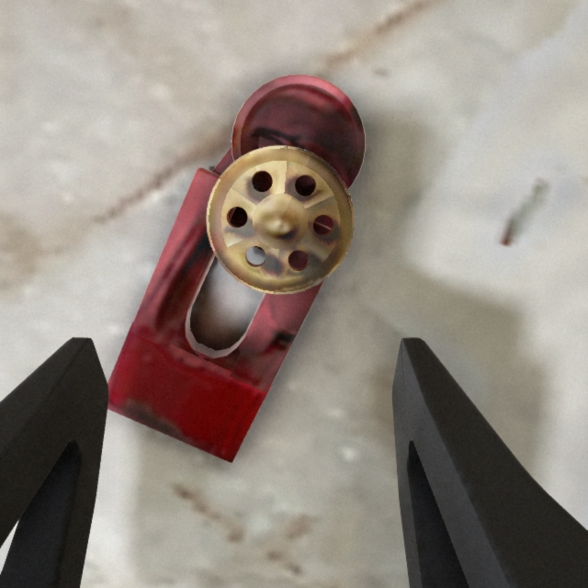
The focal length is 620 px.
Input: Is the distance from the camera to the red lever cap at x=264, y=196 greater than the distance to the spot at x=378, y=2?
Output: No.
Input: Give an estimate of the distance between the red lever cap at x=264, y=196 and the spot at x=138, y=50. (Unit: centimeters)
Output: 5.5 cm.
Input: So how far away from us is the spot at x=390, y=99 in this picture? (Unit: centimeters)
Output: 14.8 cm.
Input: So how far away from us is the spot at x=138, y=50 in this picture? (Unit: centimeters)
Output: 14.5 cm.
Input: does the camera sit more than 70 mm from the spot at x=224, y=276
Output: Yes.
